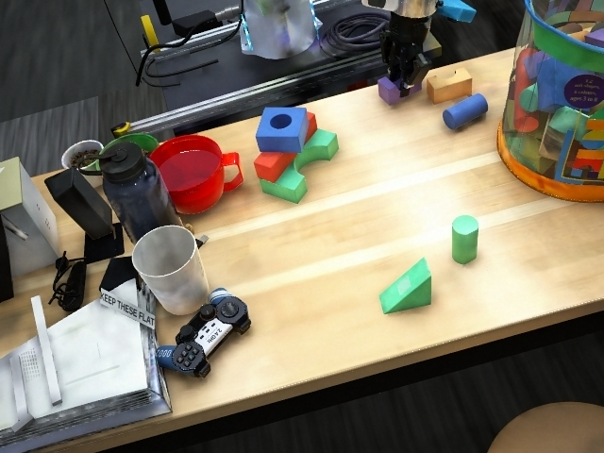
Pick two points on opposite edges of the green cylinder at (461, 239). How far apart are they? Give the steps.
Actual size ≈ 3.7 cm
Edge pixels: (452, 239), (477, 239)
Apparent size = 477 - 452 = 25 px
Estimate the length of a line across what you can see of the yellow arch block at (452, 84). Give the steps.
Actual size ≈ 8.9 cm
Edge pixels: (426, 92), (472, 79)
Apparent size = √((472 - 426)² + (92 - 79)²) = 48 px
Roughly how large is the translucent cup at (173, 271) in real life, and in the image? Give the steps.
Actual size ≈ 14.3 cm
Edge pixels: (152, 229), (193, 311)
Apparent size = √((193 - 152)² + (311 - 229)²) = 92 px
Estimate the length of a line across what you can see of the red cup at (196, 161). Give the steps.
Actual size ≈ 13.7 cm
Edge pixels: (182, 136), (217, 200)
Apparent size = √((217 - 182)² + (200 - 136)²) = 73 px
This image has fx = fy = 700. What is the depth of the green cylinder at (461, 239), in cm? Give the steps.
Depth = focal length · actual size / apparent size = 700 · 3.7 / 25 = 103.6 cm
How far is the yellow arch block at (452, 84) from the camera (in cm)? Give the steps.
Depth = focal length · actual size / apparent size = 700 · 8.9 / 48 = 129.8 cm
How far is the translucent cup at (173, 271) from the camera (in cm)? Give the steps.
Depth = focal length · actual size / apparent size = 700 · 14.3 / 92 = 108.8 cm
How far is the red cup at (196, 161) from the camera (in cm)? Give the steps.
Depth = focal length · actual size / apparent size = 700 · 13.7 / 73 = 131.4 cm
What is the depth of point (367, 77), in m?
1.532
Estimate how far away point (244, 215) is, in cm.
121.8
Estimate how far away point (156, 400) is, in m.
0.960
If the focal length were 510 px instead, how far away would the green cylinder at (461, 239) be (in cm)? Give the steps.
Depth = focal length · actual size / apparent size = 510 · 3.7 / 25 = 75.5 cm
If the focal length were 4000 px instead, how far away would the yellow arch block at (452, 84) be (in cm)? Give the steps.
Depth = focal length · actual size / apparent size = 4000 · 8.9 / 48 = 741.7 cm
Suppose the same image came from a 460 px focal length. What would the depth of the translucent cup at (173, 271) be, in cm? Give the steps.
Depth = focal length · actual size / apparent size = 460 · 14.3 / 92 = 71.5 cm
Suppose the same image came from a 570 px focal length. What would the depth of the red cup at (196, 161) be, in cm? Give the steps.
Depth = focal length · actual size / apparent size = 570 · 13.7 / 73 = 107.0 cm
